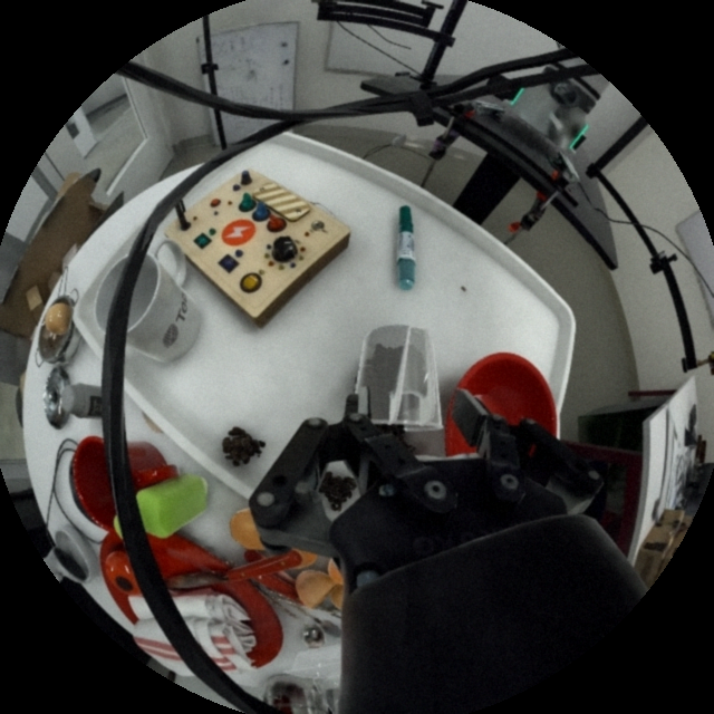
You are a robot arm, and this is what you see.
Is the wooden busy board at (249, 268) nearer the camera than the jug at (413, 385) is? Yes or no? no
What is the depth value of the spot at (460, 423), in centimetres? ~14.6 centimetres
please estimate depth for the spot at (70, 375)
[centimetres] ~20.0 centimetres
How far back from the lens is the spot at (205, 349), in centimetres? ~24.4 centimetres
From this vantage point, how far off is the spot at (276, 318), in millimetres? ~265 millimetres
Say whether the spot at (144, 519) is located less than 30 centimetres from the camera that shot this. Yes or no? yes
